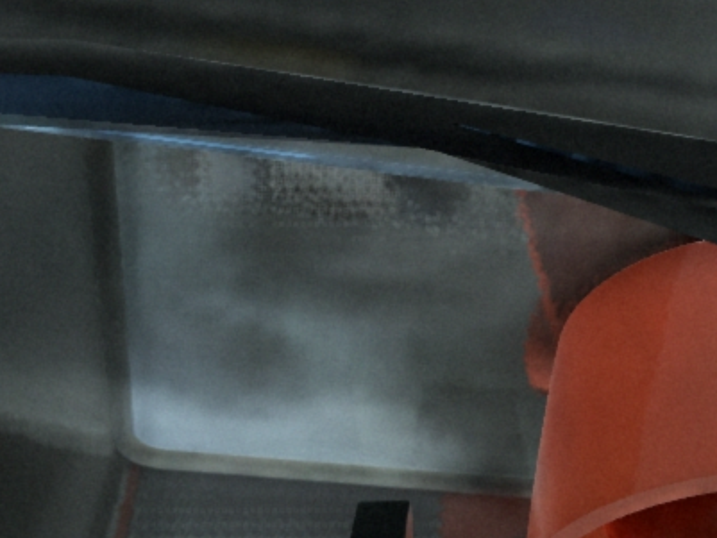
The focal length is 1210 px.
Not the pixel distance, the real one: how far is pixel (134, 340) from pixel (558, 224)?
6.7 cm.

Length of the straight line joining pixel (42, 508) and pixel (210, 272)?
3.8 cm.

Could you work out the distance between pixel (362, 463) and pixel (278, 290)?
5.1 cm.

camera to pixel (558, 224) distance pls
15.9 cm.

I need to know which of pixel (362, 463) and pixel (278, 290) is farther from the camera.
Pixel (362, 463).

How far away from the viewer does pixel (134, 340) sit?
18.4 cm.

Depth reading at pixel (42, 508)?
16.1 cm.

